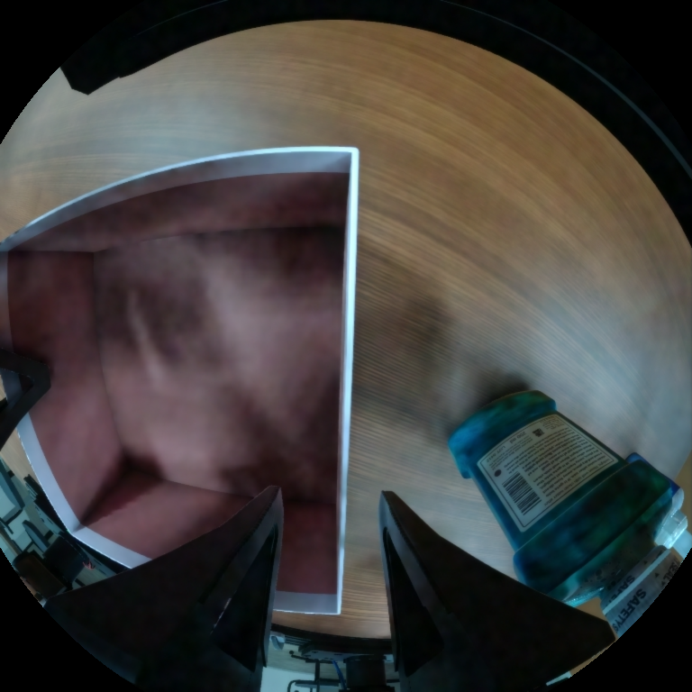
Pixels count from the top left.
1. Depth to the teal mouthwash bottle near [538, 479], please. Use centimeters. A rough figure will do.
approximately 9 centimeters
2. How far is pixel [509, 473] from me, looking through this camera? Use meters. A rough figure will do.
approximately 0.11 meters
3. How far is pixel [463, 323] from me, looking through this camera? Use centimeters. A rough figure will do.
approximately 15 centimeters
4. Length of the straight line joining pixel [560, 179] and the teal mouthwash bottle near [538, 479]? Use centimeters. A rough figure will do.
approximately 20 centimeters
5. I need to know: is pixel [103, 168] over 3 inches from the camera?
yes
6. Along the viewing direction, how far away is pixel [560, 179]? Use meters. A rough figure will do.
approximately 0.13 meters
